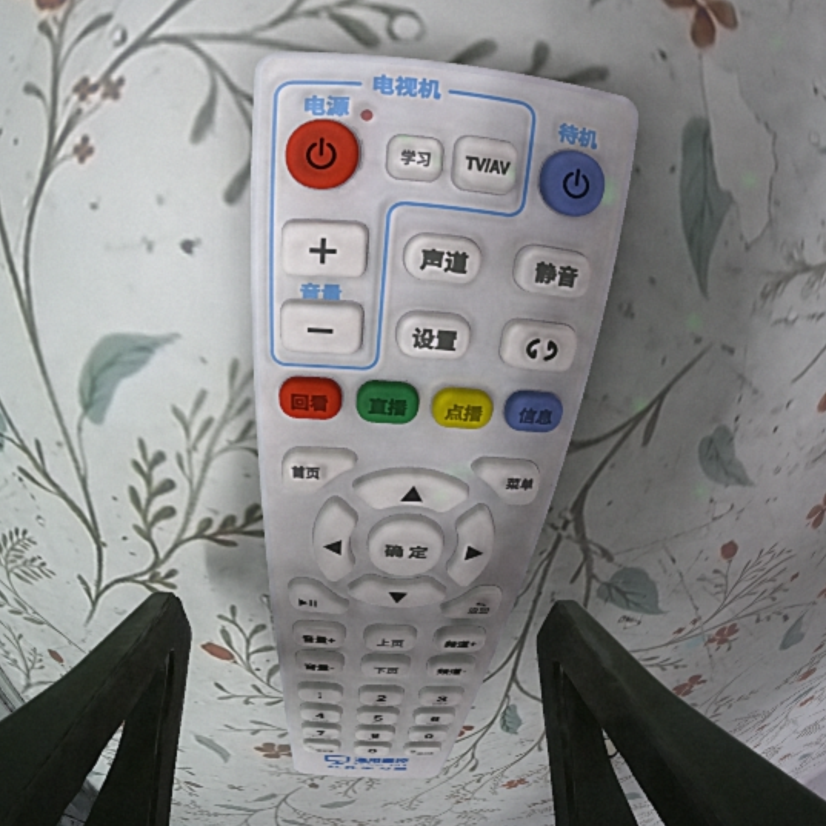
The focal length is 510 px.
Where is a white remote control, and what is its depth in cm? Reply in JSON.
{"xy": [411, 271], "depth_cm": 5.9}
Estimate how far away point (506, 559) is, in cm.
8.8
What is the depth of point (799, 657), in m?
0.16
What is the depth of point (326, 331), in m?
0.06
